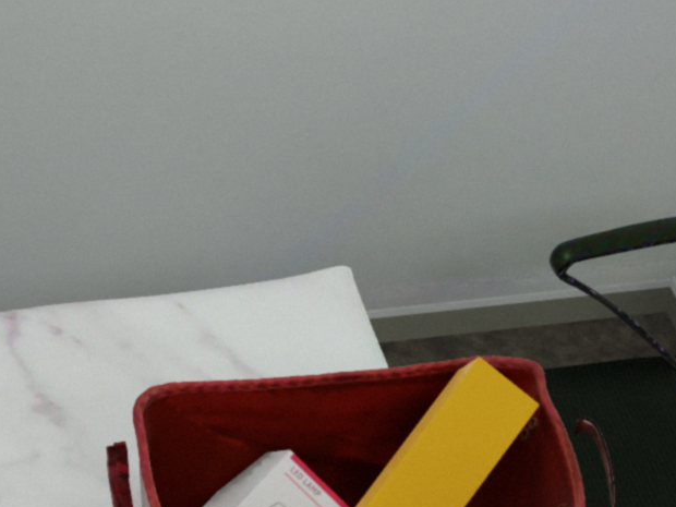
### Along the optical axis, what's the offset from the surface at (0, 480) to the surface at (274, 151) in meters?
1.11

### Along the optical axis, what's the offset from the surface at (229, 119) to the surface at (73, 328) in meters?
-0.87

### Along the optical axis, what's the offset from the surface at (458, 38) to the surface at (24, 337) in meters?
-0.89

